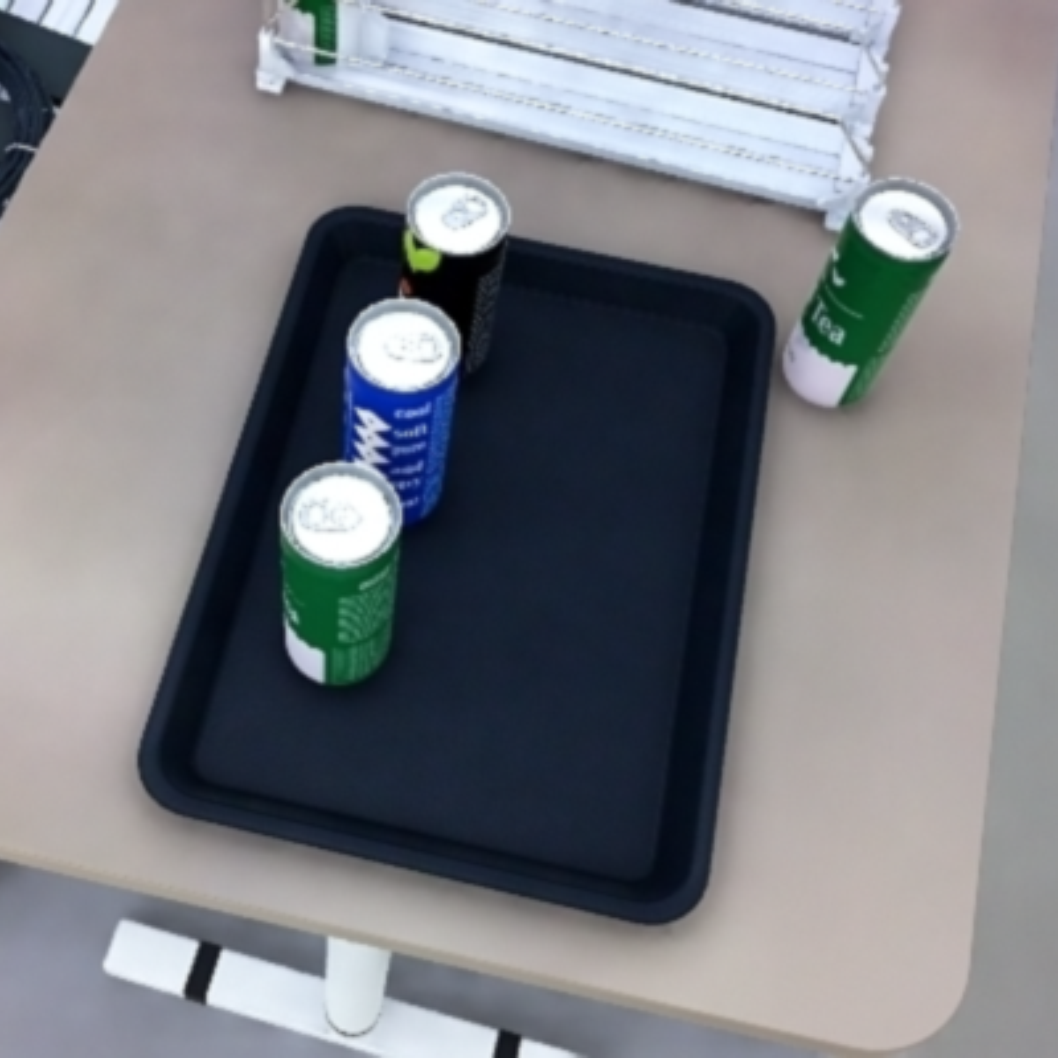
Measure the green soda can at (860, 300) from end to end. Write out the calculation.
True span ~ 13.7 cm
Edge pixels: (806, 400), (924, 185)
Span in pixels = sqrt((924 - 806)**2 + (400 - 185)**2) = 245 px
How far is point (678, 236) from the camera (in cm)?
90.4
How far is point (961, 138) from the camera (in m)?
0.951
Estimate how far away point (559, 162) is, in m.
0.929
